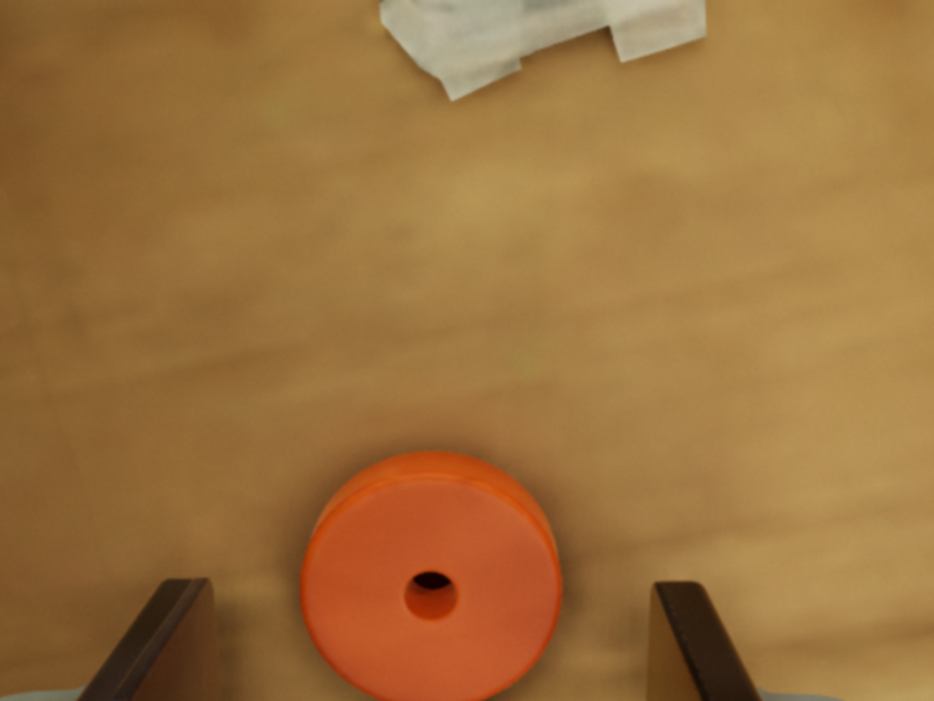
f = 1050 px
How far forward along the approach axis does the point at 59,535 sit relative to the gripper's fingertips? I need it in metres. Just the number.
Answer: 0.005
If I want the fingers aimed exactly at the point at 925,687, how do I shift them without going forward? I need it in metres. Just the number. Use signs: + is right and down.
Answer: 0.075, 0.012
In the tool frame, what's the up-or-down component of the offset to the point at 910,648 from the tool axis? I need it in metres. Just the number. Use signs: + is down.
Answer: 0.006
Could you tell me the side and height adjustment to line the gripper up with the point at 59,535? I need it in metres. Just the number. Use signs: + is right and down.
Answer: -0.055, -0.013
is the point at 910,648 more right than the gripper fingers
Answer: Yes
